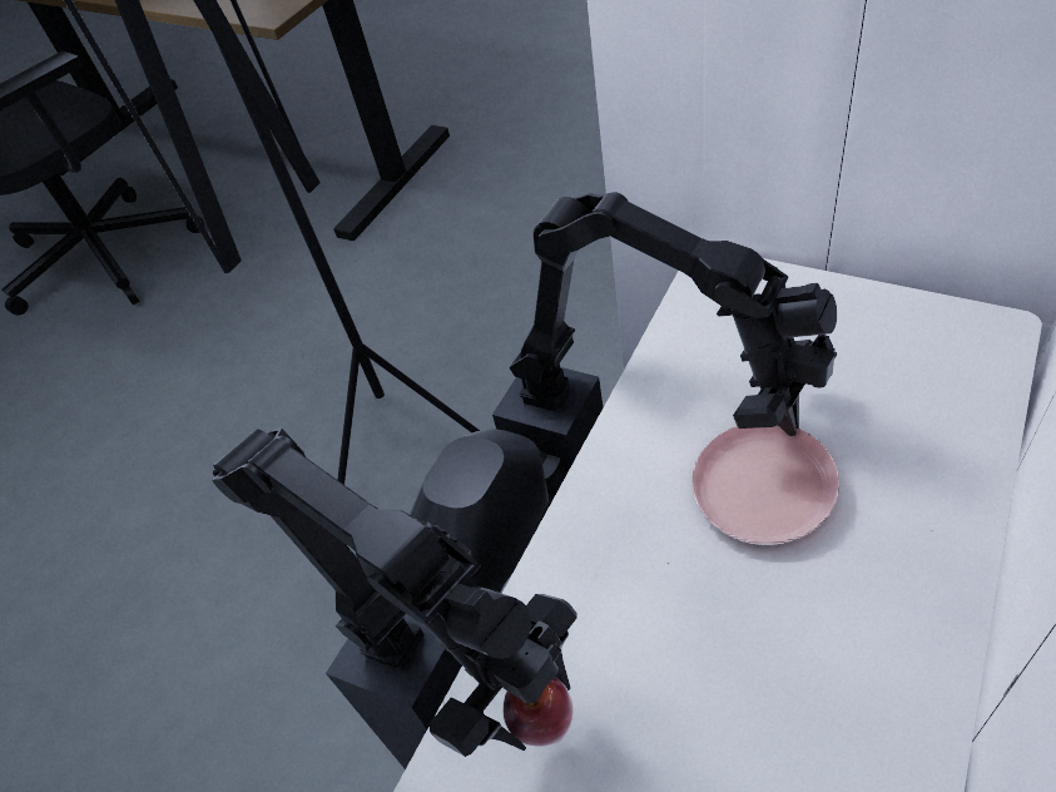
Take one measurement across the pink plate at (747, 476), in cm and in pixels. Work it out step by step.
True size ≈ 20.1 cm
Opposite edges: (691, 484), (838, 484)
Apparent size = 838 - 691 = 147 px
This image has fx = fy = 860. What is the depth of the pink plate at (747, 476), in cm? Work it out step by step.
Distance from the camera = focal length · true size / apparent size = 860 · 20.1 / 147 = 117.6 cm
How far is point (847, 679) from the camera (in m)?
1.026
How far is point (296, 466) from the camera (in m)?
0.861
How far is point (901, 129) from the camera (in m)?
1.283
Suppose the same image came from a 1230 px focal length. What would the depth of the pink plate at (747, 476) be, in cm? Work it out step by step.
Distance from the camera = focal length · true size / apparent size = 1230 · 20.1 / 147 = 168.2 cm
